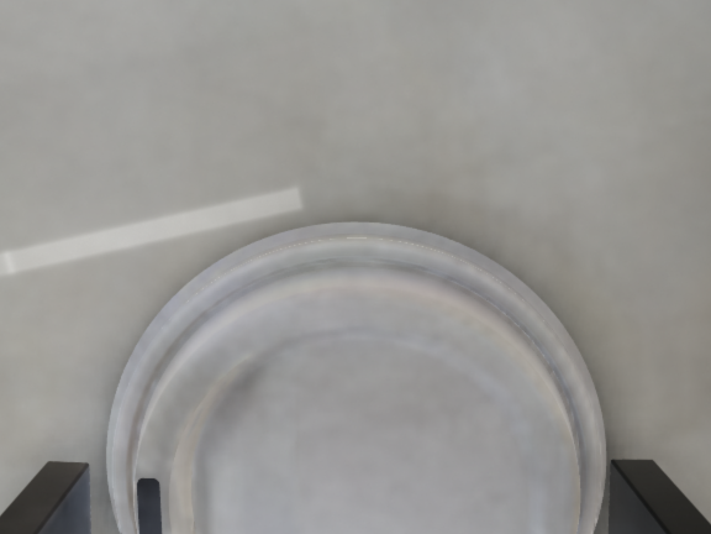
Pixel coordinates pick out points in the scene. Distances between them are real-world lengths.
The straight-line distance between the spot at pixel x=632, y=391 and the spot at pixel x=131, y=231 is 9.5 centimeters.
The spot at pixel x=632, y=391 sits 16.4 centimeters from the camera.
Seen from the camera, the spot at pixel x=573, y=202 lies at a depth of 15.9 centimeters.
Along the camera's viewing axis, the spot at pixel x=191, y=324 is 15.6 centimeters out.
In camera coordinates, the spot at pixel x=532, y=392 has a depth of 14.6 centimeters.
From the viewpoint of this photo, the spot at pixel x=224, y=71 is 15.5 centimeters away.
The actual distance between the spot at pixel x=532, y=392 and the spot at pixel x=224, y=71 is close to 7.6 centimeters.
